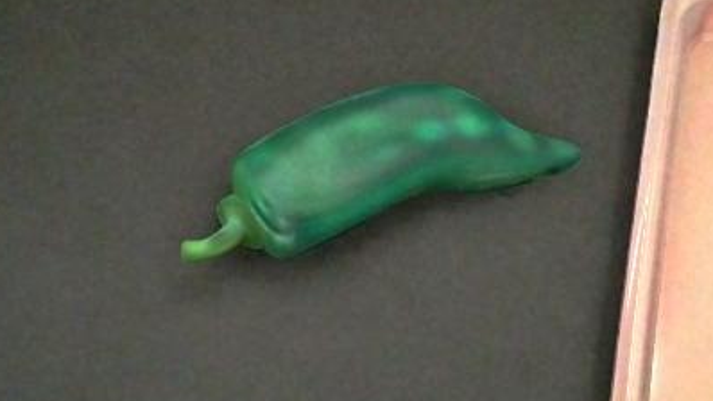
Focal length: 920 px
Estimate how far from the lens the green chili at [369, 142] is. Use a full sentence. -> Seen from the camera, the green chili at [369, 142] lies at a depth of 22.6 cm.
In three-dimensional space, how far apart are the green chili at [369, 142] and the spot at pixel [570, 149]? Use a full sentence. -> The direct distance between the green chili at [369, 142] and the spot at pixel [570, 149] works out to 5.9 cm.
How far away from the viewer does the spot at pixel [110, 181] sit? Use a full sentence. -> Relative to the camera, the spot at pixel [110, 181] sits at a depth of 24.6 cm.
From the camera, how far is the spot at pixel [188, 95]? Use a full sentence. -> The depth of the spot at pixel [188, 95] is 25.8 cm.
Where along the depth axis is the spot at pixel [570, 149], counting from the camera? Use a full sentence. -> Along the camera's viewing axis, the spot at pixel [570, 149] is 24.8 cm out.
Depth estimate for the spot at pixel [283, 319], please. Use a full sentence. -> By my estimate, the spot at pixel [283, 319] is 23.1 cm from the camera.
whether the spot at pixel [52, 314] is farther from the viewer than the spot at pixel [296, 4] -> no
